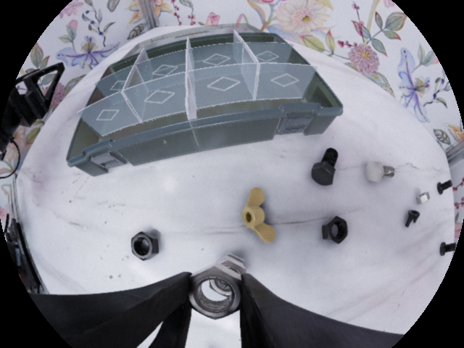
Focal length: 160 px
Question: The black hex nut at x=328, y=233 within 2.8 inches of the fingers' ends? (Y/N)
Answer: N.

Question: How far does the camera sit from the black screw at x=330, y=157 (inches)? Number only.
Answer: 5.6

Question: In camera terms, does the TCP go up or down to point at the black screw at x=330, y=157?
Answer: up

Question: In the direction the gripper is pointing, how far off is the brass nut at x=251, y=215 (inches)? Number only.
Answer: 2.3

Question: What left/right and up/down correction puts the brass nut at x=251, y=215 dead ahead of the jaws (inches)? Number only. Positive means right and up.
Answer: 0.9, 0.8

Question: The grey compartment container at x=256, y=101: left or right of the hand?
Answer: right

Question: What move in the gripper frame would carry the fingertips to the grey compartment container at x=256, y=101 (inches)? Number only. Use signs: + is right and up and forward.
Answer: 1.5, 5.7, 4.8

